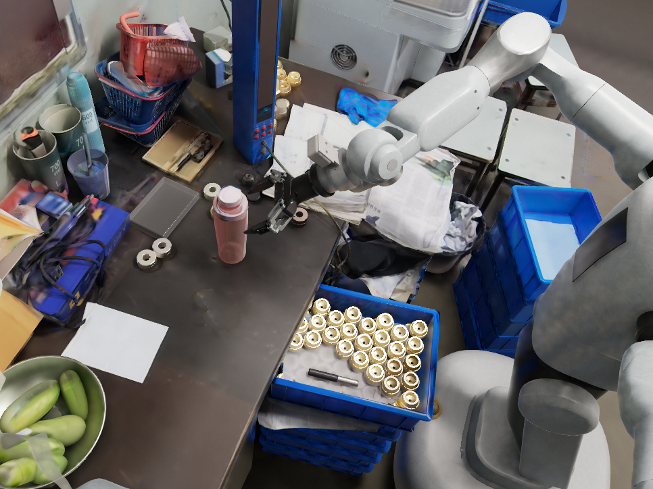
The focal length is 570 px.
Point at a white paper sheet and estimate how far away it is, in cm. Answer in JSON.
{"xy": [124, 349], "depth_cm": 111.6}
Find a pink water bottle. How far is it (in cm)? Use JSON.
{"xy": [231, 218], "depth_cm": 110.8}
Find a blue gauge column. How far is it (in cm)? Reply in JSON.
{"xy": [251, 84], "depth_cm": 123.1}
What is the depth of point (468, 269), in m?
1.99
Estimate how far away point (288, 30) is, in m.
2.76
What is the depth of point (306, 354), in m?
1.28
